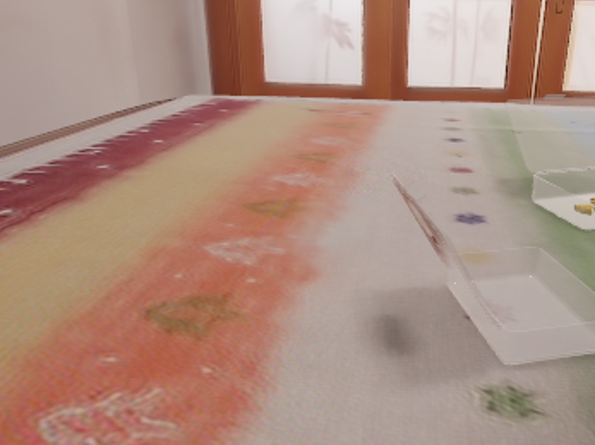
Operator: The translucent box at pixel (585, 161) and the small clear box at pixel (575, 319): which one is nearer to the camera?
Robot: small clear box
Operator: The point at (583, 373) and the point at (117, 295): which one is nearer to the camera?
Robot: point at (583, 373)
Operator: The point at (35, 339) and the point at (12, 106): which one is nearer to the camera?
Robot: point at (35, 339)
Operator: The point at (189, 158) and the point at (511, 432): which one is nearer to the camera?
Robot: point at (511, 432)
Operator: Determine the distance from the translucent box at pixel (585, 161) to the point at (35, 339). Answer in centimetres. Number only.
Robot: 37
Operator: Could you work out the distance between the small clear box at pixel (575, 319) and the point at (475, 329)? Answer in centimetres. Number only.
Robot: 5
